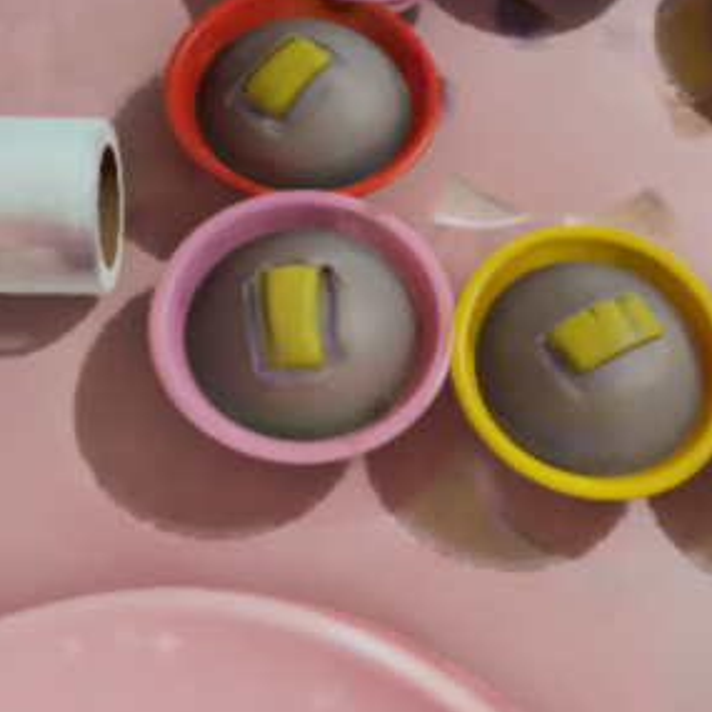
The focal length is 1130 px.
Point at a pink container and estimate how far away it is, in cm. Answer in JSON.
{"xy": [430, 306], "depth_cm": 29.9}
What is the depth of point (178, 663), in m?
0.257
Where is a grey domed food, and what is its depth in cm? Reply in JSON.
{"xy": [565, 390], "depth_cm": 28.4}
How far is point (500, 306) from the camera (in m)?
0.301
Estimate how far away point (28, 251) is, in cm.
28.3
